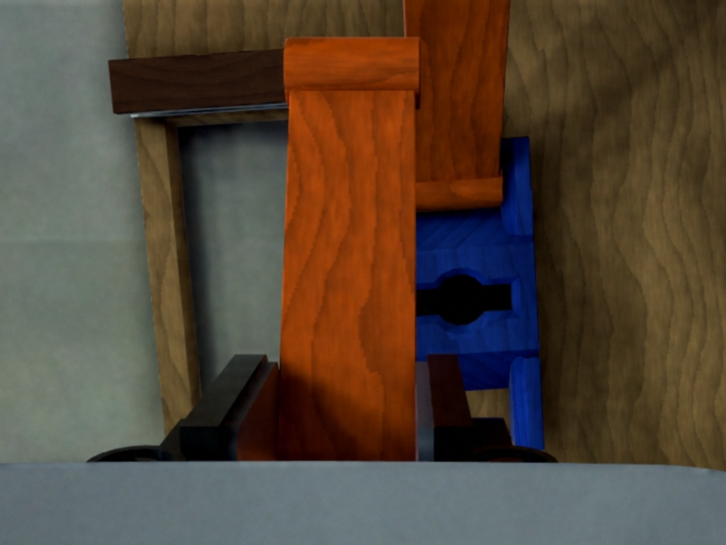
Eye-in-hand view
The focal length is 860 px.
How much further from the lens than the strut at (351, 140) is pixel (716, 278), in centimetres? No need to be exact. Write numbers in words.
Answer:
Nine centimetres
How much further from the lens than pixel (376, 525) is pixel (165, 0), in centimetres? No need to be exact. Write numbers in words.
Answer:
Eighteen centimetres
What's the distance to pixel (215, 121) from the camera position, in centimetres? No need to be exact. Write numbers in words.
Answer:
Twenty-five centimetres
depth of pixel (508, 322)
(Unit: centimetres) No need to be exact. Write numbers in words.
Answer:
Twenty-four centimetres
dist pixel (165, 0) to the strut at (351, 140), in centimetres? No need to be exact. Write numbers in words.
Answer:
Eleven centimetres
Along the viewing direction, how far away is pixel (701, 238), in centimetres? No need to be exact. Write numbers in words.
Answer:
Twenty-five centimetres
